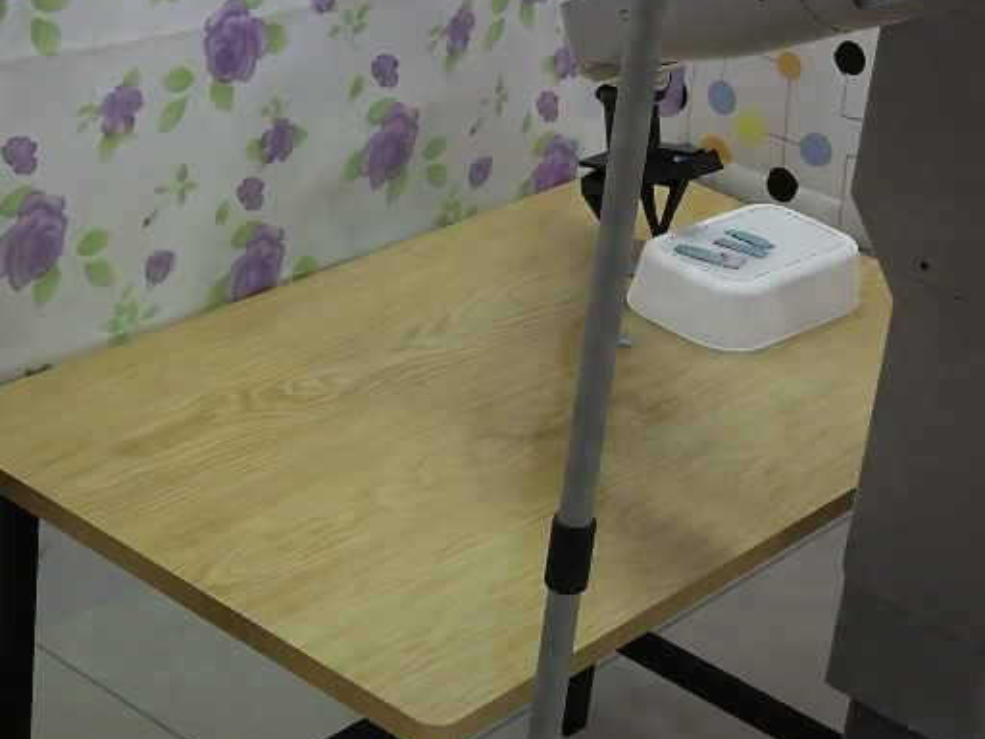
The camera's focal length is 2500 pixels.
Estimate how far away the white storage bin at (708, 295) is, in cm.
270.7
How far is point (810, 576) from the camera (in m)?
3.597
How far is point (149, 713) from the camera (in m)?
3.091
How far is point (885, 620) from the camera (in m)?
2.197
